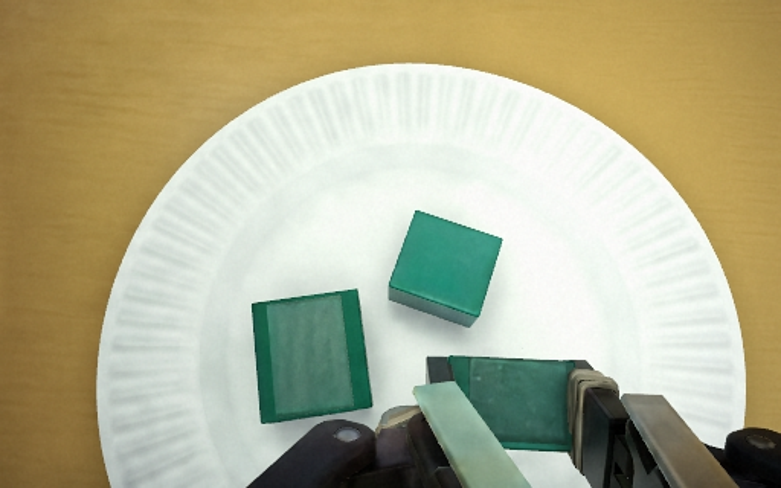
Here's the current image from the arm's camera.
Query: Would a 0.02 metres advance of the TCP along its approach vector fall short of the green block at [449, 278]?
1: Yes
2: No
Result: 1
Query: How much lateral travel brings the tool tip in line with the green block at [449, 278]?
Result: left 0.012 metres
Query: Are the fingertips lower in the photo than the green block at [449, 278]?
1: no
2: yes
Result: 2
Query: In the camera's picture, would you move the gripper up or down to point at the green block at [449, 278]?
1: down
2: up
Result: 2
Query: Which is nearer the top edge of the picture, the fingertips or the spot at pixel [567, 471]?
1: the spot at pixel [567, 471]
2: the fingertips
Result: 2
